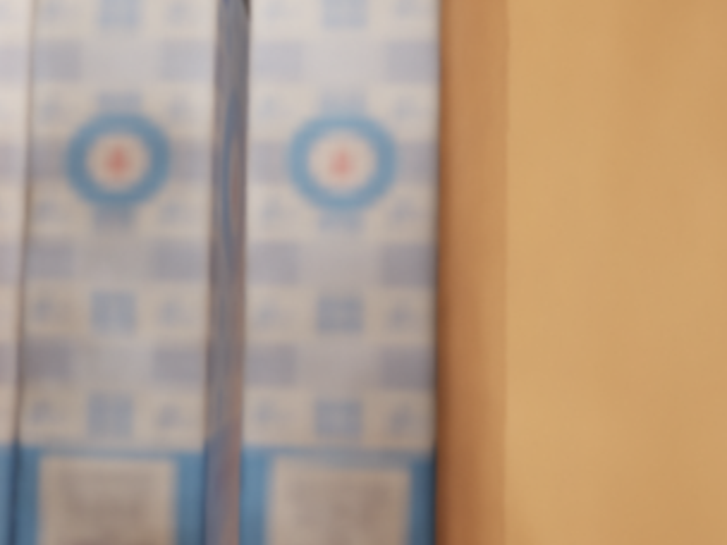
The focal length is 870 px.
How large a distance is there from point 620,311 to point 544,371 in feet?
0.11

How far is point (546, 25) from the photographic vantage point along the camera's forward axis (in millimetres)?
231

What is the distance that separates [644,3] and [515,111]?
5.5 centimetres

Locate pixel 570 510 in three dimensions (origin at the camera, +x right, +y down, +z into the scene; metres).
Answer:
(0.048, 0.057, 0.212)

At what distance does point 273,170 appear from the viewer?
0.39m

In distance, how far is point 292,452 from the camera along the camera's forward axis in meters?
0.39

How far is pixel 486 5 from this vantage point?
286mm

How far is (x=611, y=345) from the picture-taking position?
20.0 cm

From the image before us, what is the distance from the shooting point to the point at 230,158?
0.45 metres

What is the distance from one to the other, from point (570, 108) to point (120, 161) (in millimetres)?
236

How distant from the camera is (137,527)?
38.1 cm

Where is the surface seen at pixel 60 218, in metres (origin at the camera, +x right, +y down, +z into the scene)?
(-0.139, -0.025, 0.389)

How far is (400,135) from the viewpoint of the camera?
39.6cm

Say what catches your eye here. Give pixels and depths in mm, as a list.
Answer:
- long checkered pack (326, 479): 386 mm
